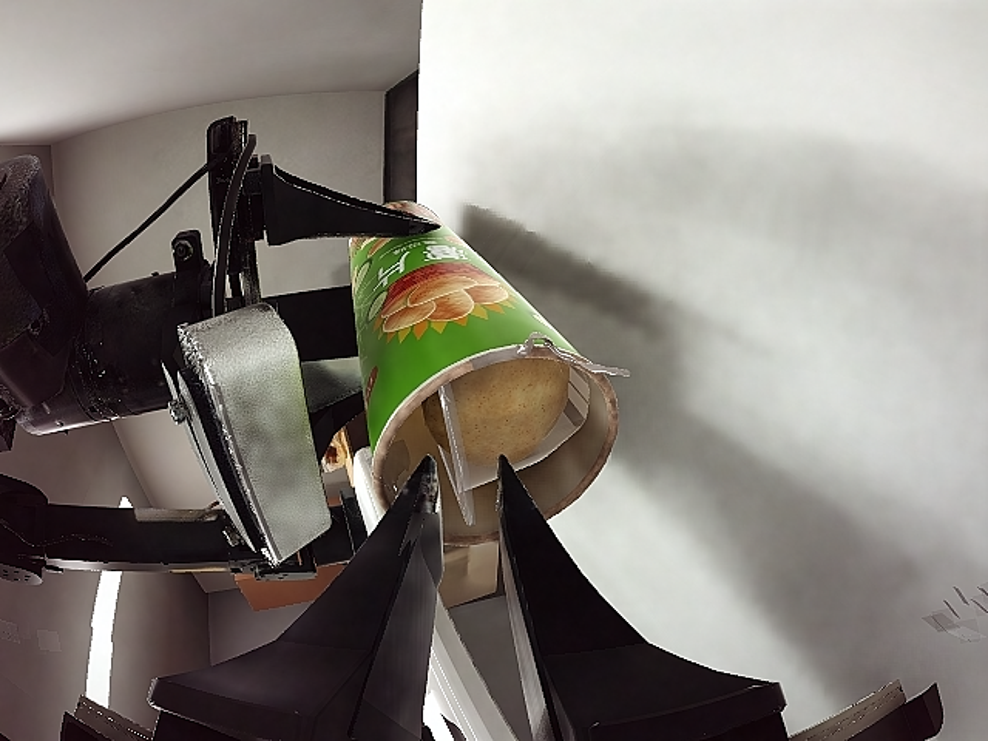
How far must I translate sideways so my jaws align with pixel (510, 329)? In centimetres, please. Positive means right. 1.1
How far to the side of the end effector does pixel (45, 292) lie? In centimetres, please. Use signs: + is right. -14.3
State whether pixel (627, 136) appears left or right of the gripper. right
Give the along-axis distance from the fingertip plane to pixel (627, 136). In centimetres, please. 7.2
